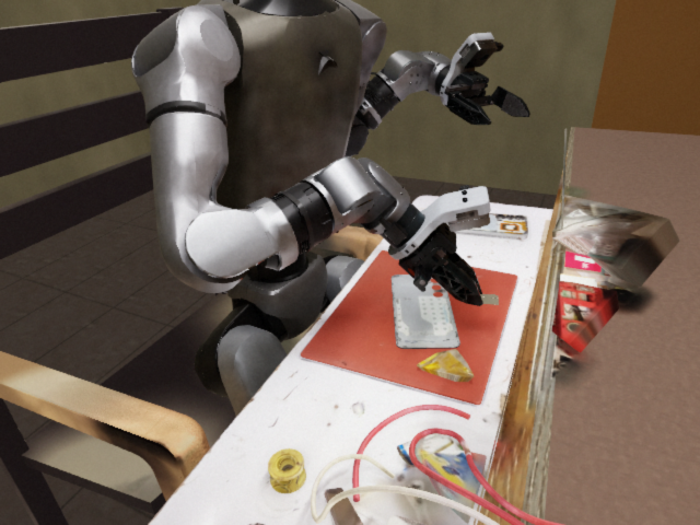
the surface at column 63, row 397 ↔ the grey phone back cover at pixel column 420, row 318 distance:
46.7cm
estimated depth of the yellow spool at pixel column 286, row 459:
43.1cm
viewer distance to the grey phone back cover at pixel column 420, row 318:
61.6cm
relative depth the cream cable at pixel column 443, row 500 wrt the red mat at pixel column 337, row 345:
-29.0cm
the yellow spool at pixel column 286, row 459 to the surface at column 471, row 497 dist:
16.4cm
